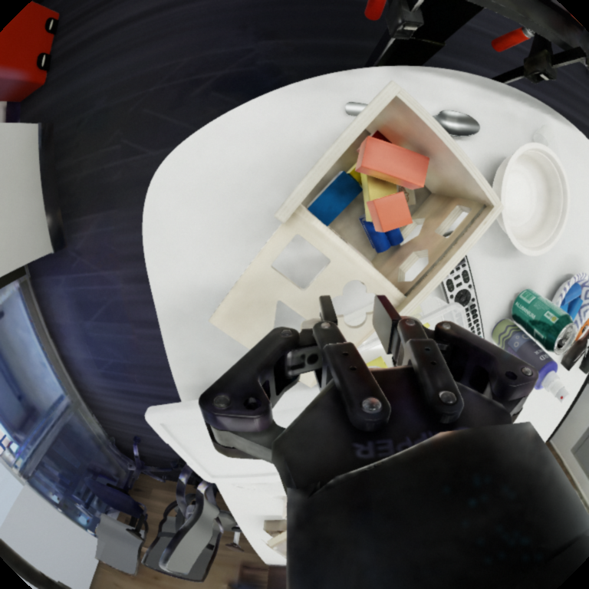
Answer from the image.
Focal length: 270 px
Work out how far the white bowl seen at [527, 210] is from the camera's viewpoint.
It's roughly 29.3 centimeters from the lens.
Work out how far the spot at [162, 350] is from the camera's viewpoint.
It's roughly 135.5 centimeters from the lens.
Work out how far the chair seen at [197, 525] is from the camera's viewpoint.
It's roughly 85.7 centimeters from the lens.
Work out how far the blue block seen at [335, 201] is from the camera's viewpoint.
It's roughly 27.6 centimeters from the lens.
